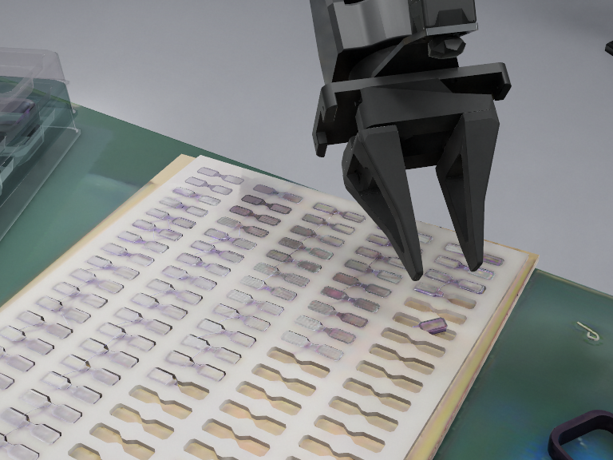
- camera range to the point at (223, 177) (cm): 61.9
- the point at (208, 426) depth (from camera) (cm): 43.9
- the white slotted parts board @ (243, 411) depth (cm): 44.6
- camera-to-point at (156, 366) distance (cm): 46.9
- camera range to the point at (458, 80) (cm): 46.8
